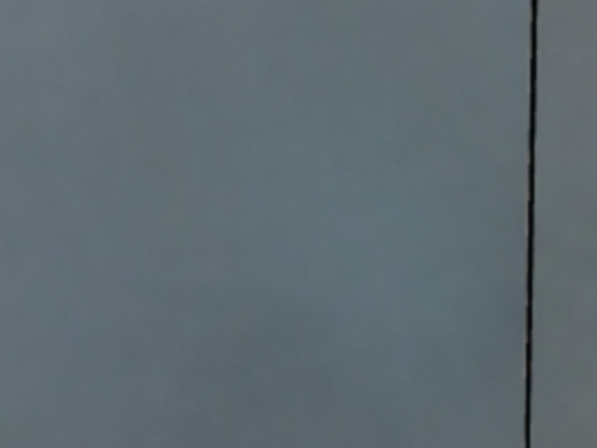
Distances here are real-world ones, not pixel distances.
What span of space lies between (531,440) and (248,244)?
19.1 cm

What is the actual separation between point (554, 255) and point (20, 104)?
0.908 feet

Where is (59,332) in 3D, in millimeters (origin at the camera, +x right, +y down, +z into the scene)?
(-127, 58, 919)

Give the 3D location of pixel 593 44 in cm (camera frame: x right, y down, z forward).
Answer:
(13.9, -8.5, 79.2)

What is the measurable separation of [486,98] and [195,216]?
0.536 ft

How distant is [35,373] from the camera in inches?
36.84

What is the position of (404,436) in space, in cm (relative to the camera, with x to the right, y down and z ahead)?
(5.8, 11.6, 92.9)

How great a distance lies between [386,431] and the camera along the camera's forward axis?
0.929 meters

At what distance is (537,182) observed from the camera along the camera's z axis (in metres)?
0.835

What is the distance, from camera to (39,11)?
819mm

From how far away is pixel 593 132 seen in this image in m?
0.817

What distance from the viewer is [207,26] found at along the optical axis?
812 millimetres

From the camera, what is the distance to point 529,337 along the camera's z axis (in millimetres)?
886

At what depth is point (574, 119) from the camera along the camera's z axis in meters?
0.814

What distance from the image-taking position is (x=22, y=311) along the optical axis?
36.00 inches
